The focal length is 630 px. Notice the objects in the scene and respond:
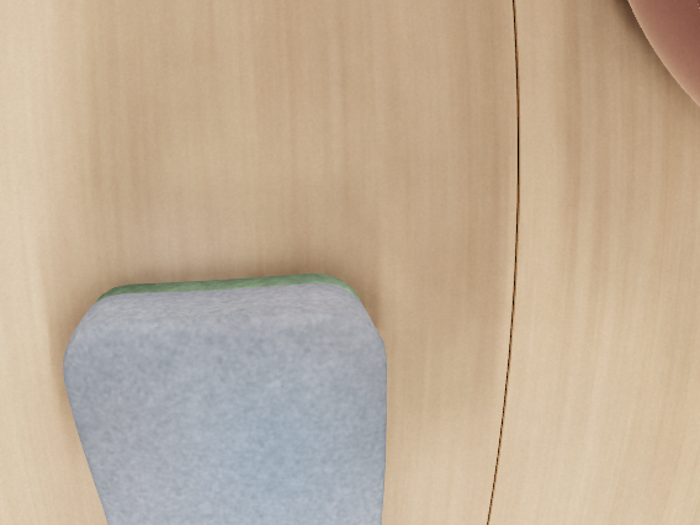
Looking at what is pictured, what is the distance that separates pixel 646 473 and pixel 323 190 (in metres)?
0.14

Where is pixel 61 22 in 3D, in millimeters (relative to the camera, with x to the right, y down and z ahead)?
(-64, -54, 125)

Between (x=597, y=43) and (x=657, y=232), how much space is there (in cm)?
5.3

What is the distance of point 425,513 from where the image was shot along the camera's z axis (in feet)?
0.56

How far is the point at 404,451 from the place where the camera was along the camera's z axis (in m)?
0.16

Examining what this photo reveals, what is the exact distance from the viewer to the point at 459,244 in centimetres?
15.3

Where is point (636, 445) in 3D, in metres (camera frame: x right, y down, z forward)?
(0.090, 0.057, 0.179)

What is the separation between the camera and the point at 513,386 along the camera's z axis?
16.5 centimetres

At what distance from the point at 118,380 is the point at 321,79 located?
7.8 cm

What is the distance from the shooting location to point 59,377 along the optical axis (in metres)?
0.14

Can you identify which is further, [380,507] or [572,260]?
[572,260]

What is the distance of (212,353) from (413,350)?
57 mm

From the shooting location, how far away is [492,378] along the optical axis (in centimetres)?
16.3

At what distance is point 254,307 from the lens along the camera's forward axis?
125 mm

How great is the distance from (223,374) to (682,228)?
0.13 m

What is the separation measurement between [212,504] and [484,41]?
4.77 inches

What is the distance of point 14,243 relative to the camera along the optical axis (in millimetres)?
135

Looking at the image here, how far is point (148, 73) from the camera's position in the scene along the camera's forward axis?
0.13 m

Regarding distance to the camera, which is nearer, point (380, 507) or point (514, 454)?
point (380, 507)

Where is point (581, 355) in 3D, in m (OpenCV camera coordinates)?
(0.064, 0.026, 0.167)
